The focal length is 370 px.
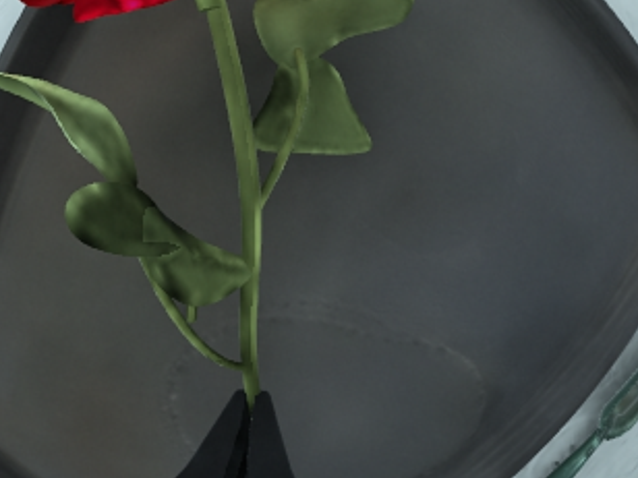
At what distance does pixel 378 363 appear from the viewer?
14.5cm

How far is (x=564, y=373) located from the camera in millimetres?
151

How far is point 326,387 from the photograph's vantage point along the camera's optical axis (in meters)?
0.146

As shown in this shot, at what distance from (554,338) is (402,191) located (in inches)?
4.29

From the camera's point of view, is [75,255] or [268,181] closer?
[268,181]

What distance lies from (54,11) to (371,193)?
5.33 inches

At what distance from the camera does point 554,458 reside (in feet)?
0.594

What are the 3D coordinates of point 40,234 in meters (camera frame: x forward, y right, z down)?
(0.121, -0.114, -0.002)

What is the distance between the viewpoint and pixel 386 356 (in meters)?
0.144

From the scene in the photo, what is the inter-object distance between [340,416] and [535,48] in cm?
17.7

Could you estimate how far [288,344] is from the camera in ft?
0.458

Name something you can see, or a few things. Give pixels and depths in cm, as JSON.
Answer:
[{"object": "green trowel", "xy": [628, 414], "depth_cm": 17.0}]

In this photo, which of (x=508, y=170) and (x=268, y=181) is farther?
(x=508, y=170)

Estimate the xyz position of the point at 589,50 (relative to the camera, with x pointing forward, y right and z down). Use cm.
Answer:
(11.7, 12.0, -8.2)

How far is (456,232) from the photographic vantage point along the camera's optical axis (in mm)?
135

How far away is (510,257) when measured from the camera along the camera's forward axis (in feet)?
0.456

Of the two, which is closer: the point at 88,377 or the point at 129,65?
the point at 129,65

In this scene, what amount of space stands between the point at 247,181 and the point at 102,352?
0.123 meters
